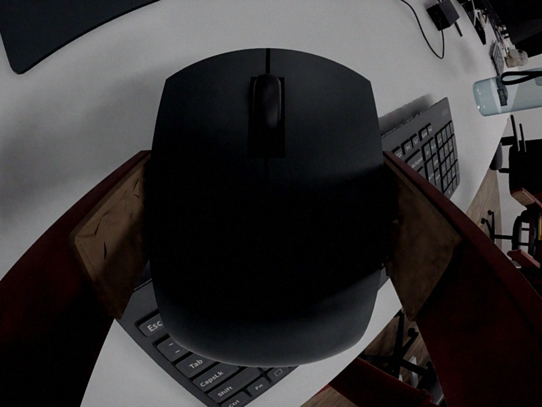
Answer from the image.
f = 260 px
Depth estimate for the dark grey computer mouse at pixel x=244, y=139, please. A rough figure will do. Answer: 5 cm
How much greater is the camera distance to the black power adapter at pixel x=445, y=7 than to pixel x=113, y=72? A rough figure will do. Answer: 20 cm
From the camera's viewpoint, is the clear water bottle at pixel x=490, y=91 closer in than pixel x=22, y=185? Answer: No
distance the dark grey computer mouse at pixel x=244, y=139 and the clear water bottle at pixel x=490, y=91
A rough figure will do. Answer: 63 cm
